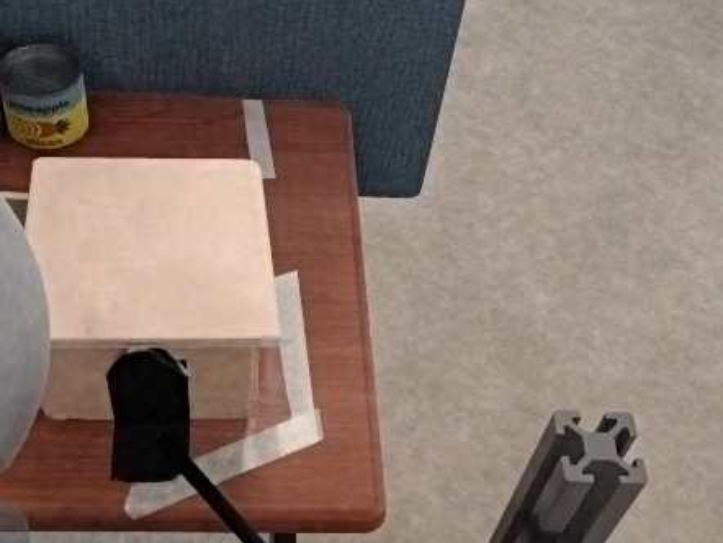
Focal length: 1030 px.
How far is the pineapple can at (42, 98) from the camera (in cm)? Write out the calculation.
True size ≈ 8.2 cm
Endpoints: (36, 44), (49, 150)
Size in the image = sqrt((49 - 36)^2 + (150 - 44)^2) = 107 px
Depth = focal length * true size / size in the image = 1030 * 8.2 / 107 = 78.9 cm
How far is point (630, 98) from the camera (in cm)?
193.5
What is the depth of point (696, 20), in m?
2.093
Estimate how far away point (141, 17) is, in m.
0.798
